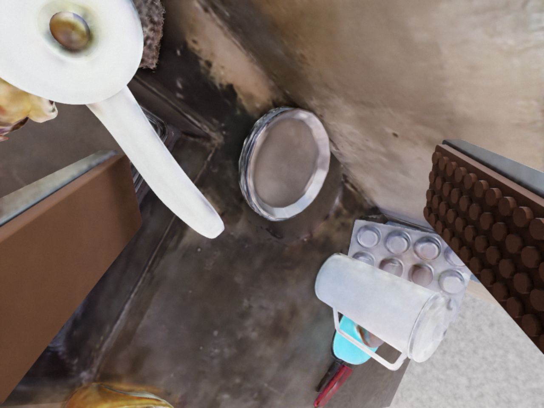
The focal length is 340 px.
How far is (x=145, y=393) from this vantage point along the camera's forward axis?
0.559 metres

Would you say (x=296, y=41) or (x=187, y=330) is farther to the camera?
(x=187, y=330)

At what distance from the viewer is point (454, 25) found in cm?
31.4

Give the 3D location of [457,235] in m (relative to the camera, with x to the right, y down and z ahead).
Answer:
(0.040, 0.007, 0.075)

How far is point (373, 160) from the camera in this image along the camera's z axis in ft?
2.288

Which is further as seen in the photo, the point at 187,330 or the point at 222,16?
the point at 187,330

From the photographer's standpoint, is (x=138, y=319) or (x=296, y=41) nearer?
(x=296, y=41)

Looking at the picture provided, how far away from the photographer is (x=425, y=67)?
15.05 inches

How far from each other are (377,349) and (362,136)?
3.483ft

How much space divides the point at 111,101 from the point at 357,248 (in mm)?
940

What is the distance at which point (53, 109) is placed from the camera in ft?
0.309

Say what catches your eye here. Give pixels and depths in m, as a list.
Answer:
- round lid (439, 324): 0.735 m
- round metal plate (287, 154): 0.639 m
- white lidded container (371, 286): 0.787 m
- white tap (46, 63): 0.057 m

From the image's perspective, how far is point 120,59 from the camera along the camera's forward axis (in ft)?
0.209

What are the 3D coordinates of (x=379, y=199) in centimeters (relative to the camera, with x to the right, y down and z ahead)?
(29.2, -1.1, 93.1)

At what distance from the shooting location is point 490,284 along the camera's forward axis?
0.062 metres

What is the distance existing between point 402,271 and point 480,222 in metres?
0.930

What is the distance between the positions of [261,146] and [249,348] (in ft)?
1.516

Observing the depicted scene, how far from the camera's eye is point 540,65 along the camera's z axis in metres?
0.308
